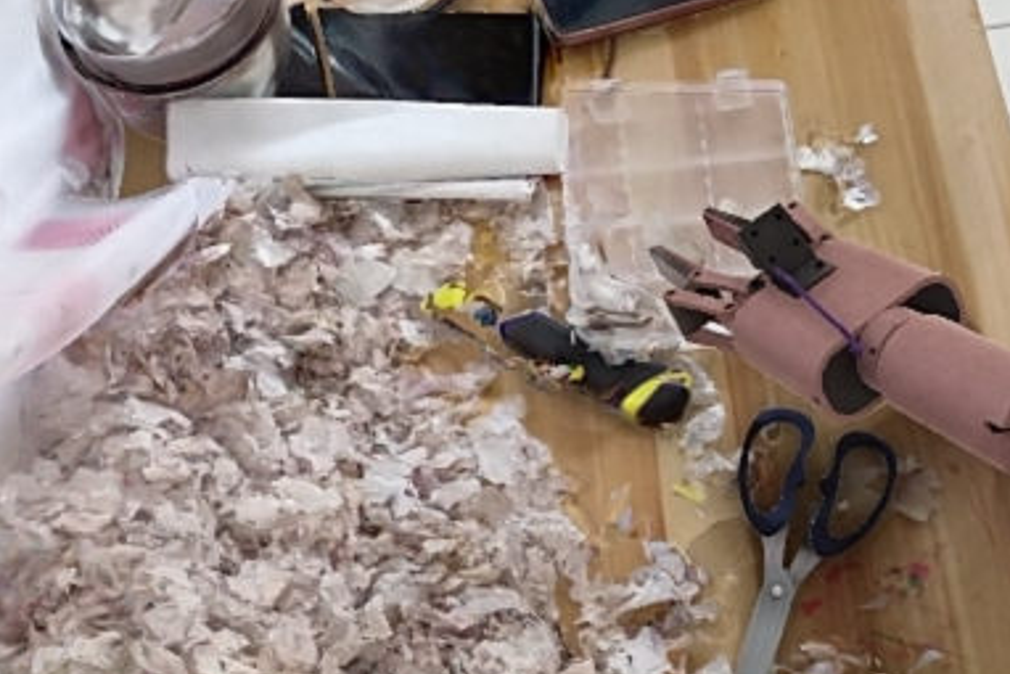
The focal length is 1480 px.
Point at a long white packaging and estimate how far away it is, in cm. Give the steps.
Pixel: (411, 167)
Endpoints: (164, 149), (565, 149)
Apparent size = 565 - 164 = 401 px
Physical size: about 25.8 cm
Distance from the camera = focal length * physical size / apparent size = 1480 * 25.8 / 401 = 95.2 cm
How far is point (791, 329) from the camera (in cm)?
72.4
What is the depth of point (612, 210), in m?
0.931
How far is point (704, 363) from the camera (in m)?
0.896
